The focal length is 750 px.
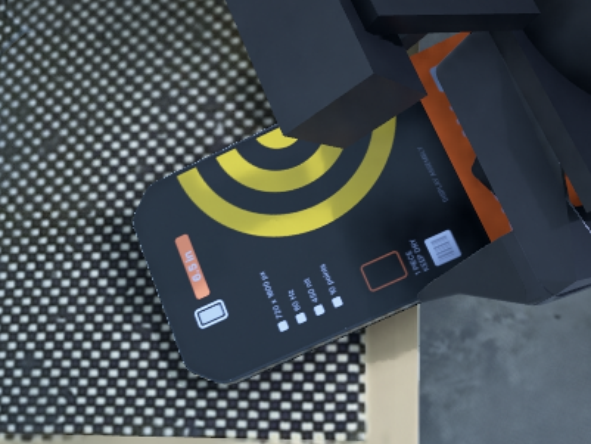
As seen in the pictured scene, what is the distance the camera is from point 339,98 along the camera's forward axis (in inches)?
5.49

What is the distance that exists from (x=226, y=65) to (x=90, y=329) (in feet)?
0.426

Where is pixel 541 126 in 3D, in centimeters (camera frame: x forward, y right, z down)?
(18.3, 6.0, -2.3)

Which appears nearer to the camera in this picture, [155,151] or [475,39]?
[475,39]

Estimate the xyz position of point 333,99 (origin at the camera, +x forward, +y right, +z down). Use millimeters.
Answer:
(140, 7, -23)

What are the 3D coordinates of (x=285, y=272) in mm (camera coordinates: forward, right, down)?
(285, -4, 19)

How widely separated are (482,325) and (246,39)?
0.913 metres

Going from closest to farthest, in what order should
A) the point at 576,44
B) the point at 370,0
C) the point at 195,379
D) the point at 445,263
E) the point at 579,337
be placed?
the point at 370,0 < the point at 576,44 < the point at 445,263 < the point at 195,379 < the point at 579,337

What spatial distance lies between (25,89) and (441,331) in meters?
0.768

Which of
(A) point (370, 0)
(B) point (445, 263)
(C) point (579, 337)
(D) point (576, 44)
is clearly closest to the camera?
(A) point (370, 0)

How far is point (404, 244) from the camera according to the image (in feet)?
0.913

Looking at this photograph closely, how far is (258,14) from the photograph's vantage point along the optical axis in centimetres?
15.0

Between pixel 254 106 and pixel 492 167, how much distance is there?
0.153m

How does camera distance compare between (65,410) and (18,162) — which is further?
(18,162)

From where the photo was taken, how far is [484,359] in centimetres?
100.0

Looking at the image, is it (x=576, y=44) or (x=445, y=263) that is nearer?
(x=576, y=44)

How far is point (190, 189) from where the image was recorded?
0.980ft

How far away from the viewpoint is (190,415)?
1.009 feet

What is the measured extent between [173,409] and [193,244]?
0.071 m

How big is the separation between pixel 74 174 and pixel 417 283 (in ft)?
0.539

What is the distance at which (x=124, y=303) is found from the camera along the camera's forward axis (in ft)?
1.059

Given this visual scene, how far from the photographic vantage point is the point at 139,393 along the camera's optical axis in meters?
0.314

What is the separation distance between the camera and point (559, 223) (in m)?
0.187
